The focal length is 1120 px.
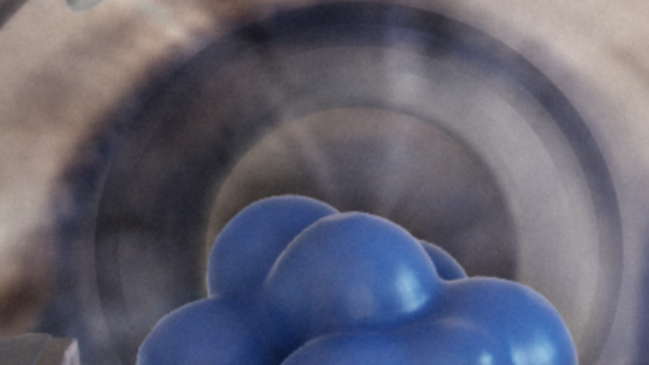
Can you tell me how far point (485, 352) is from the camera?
95 mm

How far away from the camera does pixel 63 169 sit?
12.1 centimetres

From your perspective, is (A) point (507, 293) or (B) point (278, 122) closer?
(A) point (507, 293)

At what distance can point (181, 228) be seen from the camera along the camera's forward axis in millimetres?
130

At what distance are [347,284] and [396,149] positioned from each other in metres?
0.031

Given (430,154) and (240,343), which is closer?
(240,343)

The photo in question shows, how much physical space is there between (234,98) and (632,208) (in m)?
0.046

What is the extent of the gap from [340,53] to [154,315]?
3.8cm

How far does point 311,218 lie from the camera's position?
115 mm

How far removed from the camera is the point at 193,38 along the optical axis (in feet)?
0.391

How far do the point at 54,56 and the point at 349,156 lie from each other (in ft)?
0.118

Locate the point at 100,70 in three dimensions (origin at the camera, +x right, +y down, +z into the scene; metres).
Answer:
(-0.023, -0.012, 0.116)

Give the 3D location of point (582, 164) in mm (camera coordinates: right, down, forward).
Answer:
(29, -2, 126)

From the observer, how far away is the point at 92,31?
0.110 meters

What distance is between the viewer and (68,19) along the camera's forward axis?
10.5 cm

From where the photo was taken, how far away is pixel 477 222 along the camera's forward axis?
0.428 feet
